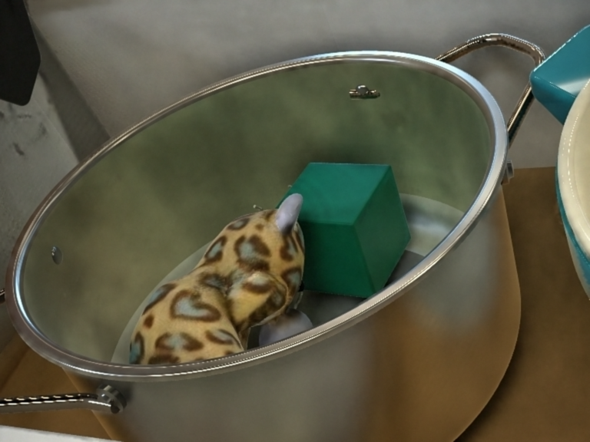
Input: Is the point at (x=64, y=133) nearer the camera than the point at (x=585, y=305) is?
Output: nope
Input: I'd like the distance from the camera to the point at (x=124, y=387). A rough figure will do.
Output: 7 inches
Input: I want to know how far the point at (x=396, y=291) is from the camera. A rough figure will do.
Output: 6 inches
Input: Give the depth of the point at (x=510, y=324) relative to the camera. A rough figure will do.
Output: 8 inches
